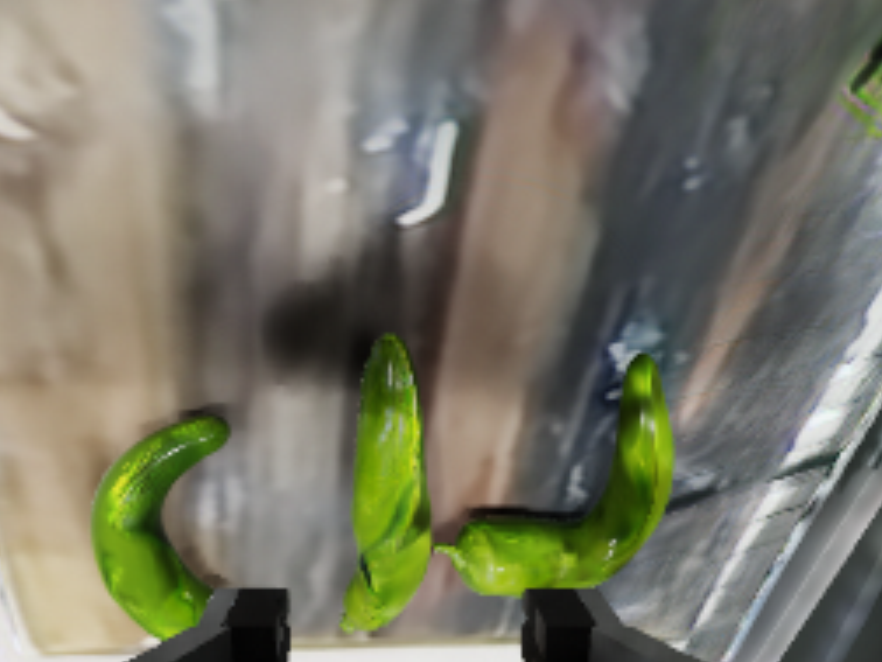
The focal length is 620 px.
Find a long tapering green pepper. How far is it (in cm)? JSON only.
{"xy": [379, 492], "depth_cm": 26.2}
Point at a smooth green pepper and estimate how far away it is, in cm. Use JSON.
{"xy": [145, 478], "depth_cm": 25.4}
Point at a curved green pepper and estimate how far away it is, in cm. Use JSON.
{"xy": [645, 436], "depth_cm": 28.2}
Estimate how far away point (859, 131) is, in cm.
24.7
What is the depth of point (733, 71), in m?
0.229
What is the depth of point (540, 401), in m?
0.296
